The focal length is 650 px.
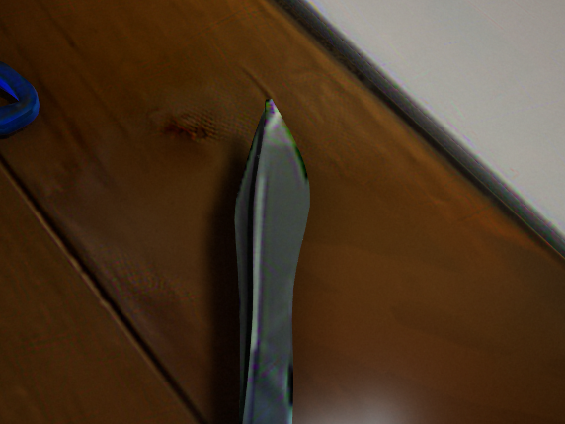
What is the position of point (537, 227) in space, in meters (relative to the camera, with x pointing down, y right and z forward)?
(0.004, 0.064, 0.166)

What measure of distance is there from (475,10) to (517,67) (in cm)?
2.3

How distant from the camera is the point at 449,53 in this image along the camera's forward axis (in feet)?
0.610

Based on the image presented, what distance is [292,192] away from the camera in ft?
0.450

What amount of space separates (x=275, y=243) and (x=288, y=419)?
3.4 cm

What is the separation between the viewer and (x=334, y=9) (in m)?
0.189

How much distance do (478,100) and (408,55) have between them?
0.023 metres

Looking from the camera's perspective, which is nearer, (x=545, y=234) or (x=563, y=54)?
(x=545, y=234)

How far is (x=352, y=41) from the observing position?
18.4cm

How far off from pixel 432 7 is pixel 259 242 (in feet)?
0.341

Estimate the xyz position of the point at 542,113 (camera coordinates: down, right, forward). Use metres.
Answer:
(-0.027, 0.071, 0.179)

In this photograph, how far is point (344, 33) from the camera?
0.185 m

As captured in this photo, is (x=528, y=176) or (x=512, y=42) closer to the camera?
(x=528, y=176)

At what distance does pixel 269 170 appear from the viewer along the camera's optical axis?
0.139m

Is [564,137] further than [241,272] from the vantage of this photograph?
Yes

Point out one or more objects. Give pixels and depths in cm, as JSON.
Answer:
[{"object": "metal tweezers", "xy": [258, 236], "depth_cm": 13.2}]

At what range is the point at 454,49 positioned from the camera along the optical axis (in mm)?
187

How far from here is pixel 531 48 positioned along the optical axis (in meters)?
0.190
